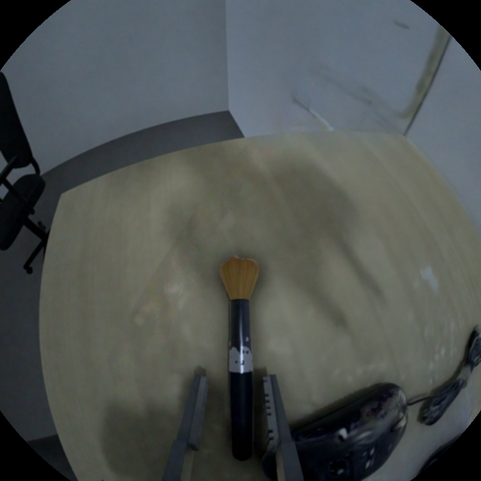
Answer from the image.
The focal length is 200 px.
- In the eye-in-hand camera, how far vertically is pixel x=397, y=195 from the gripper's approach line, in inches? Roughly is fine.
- 4 inches up.
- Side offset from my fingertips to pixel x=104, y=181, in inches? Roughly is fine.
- 6 inches left.
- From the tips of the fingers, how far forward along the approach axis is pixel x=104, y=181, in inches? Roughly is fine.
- 5 inches.
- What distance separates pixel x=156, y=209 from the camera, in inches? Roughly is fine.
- 7 inches.
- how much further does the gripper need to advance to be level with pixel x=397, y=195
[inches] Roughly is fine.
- 5 inches.
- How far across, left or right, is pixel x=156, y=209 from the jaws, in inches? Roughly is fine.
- 3 inches left.
